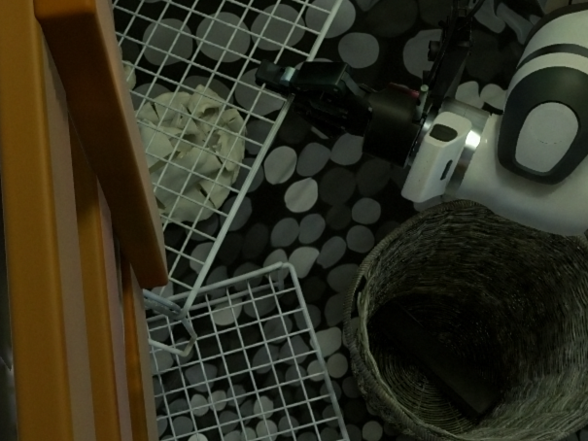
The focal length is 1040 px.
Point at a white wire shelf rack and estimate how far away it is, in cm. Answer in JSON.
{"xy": [220, 286], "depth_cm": 124.7}
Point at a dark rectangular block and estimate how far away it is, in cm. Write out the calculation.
Location: (433, 363)
Edge pixels: (383, 309), (488, 406)
Size in the image = sqrt((488 - 383)**2 + (406 - 309)**2) = 143 px
True size ~ 17.7 cm
Distance = focal length * true size / size in the image = 1040 * 17.7 / 143 = 128.7 cm
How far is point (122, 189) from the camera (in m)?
0.584
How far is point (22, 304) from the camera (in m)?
0.379
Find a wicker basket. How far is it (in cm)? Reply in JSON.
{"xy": [533, 399], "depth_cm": 123.4}
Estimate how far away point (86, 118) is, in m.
0.498
